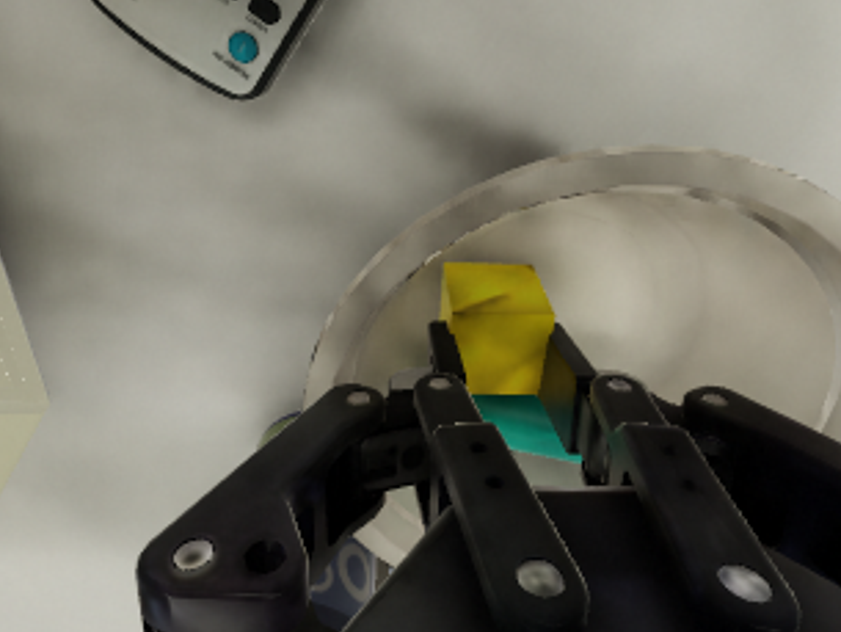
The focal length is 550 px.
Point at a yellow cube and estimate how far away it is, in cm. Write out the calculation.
Location: (489, 302)
Edge pixels: (497, 265), (497, 393)
Span in pixels = 393 - 265 = 128 px
Physical span: about 3.9 cm
Depth = focal length * physical span / span in pixels = 550 * 3.9 / 128 = 16.8 cm
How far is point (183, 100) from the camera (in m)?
0.164
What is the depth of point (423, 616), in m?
0.071
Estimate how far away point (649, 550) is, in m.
0.082
